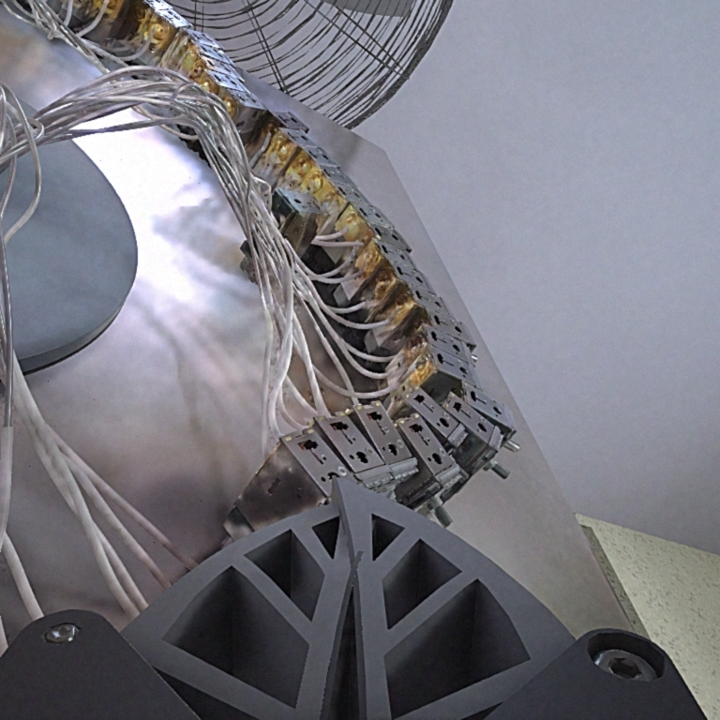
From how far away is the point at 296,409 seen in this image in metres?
0.433

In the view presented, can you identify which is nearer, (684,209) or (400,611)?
(400,611)

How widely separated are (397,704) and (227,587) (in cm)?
2.3

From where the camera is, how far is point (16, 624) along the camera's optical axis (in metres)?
0.248

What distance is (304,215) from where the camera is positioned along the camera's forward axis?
1.586ft

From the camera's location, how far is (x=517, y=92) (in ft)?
4.732

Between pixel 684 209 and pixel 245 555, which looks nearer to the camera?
pixel 245 555

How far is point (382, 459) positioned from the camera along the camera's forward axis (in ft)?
1.069

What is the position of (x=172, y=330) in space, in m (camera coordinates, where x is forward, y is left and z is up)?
(0.418, 0.109, 0.017)

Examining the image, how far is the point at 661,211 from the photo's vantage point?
5.659 feet

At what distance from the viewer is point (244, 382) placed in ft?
1.385

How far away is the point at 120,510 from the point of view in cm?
30.7

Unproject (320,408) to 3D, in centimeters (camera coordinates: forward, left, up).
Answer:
(39.5, 2.2, -2.7)

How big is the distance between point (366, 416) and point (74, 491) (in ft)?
0.447

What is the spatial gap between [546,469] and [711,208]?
1.452 meters

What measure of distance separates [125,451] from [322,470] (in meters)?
0.101

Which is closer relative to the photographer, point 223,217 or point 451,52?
point 223,217

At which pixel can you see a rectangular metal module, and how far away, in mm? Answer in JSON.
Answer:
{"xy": [377, 304], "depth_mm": 503}
